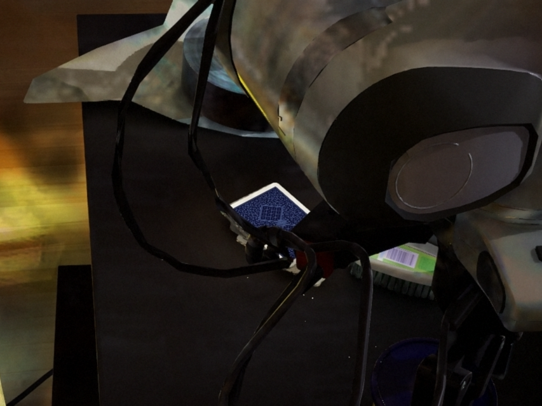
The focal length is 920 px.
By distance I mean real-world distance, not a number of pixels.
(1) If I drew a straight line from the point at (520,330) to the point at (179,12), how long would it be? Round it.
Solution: 69 cm
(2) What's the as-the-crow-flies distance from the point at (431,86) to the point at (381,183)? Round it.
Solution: 5 cm
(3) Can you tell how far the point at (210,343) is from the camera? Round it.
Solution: 75 cm
